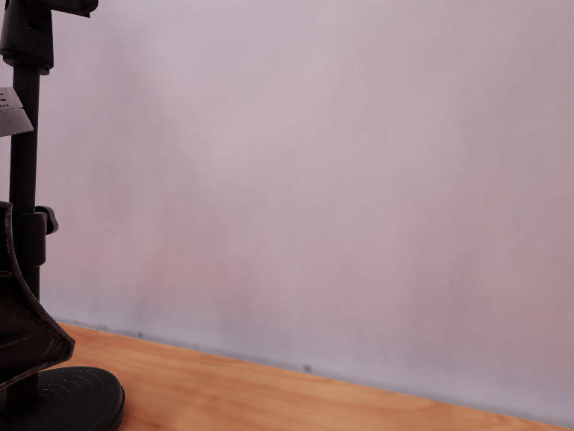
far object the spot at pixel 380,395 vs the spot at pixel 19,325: The spot at pixel 380,395
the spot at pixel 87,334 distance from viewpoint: 32.5 cm
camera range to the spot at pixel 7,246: 13.8 cm
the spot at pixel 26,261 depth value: 16.5 cm
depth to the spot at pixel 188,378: 24.7 cm
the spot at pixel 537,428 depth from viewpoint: 20.1 cm
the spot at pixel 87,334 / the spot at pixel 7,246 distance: 24.8 cm
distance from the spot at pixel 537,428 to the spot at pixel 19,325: 36.5 cm
